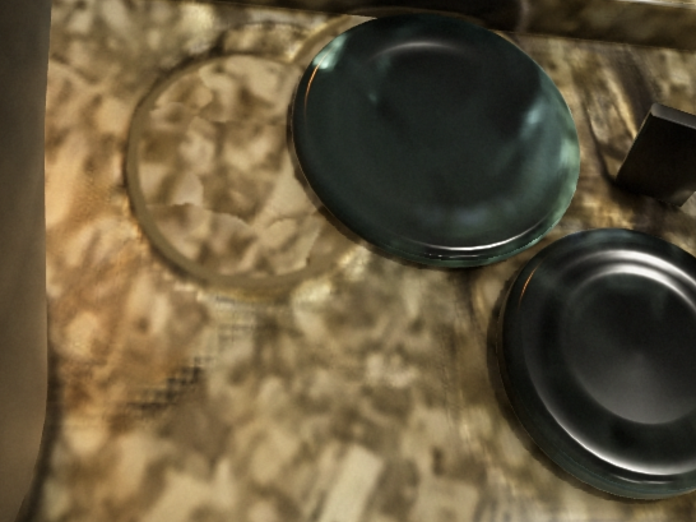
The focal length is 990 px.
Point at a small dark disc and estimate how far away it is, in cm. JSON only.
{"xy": [404, 179], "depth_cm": 28.8}
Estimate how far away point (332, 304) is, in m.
0.269
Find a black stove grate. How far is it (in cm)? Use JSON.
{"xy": [662, 149], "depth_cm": 28.9}
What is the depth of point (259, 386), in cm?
25.3
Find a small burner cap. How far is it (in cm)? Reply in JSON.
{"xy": [632, 366], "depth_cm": 27.1}
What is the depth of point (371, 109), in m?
0.298
